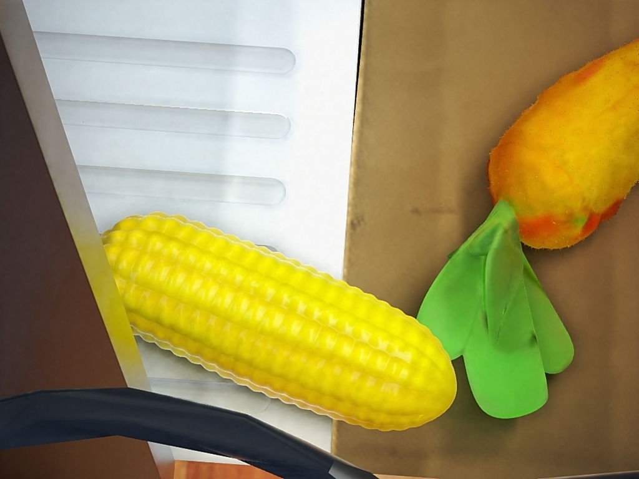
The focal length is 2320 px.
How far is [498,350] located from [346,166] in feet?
0.280

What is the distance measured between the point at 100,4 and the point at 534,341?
15.3cm

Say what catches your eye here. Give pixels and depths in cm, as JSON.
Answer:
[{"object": "yellow corn toy", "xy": [258, 347], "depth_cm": 54.0}, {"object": "orange carrot toy", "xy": [490, 284], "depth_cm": 64.7}]

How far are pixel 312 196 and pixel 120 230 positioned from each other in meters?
0.057

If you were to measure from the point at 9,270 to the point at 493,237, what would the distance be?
0.263 meters

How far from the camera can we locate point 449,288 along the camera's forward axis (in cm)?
64.3

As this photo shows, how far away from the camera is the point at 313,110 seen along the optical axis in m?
0.592

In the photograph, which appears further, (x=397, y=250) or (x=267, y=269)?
(x=397, y=250)

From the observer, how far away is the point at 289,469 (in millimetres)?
265

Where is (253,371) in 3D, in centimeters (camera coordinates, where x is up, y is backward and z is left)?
(-3.1, -54.4, 1.5)

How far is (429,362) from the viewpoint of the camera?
541 millimetres

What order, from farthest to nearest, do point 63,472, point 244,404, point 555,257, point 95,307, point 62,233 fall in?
point 555,257, point 244,404, point 63,472, point 95,307, point 62,233

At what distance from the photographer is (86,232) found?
40.5 cm

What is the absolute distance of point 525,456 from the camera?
656 mm

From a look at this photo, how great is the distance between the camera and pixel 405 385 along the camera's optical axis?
1.768 feet

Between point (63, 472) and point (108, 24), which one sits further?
point (108, 24)

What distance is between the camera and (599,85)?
656 mm

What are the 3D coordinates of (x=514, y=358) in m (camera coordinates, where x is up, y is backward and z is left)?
(-0.033, -0.641, -0.054)
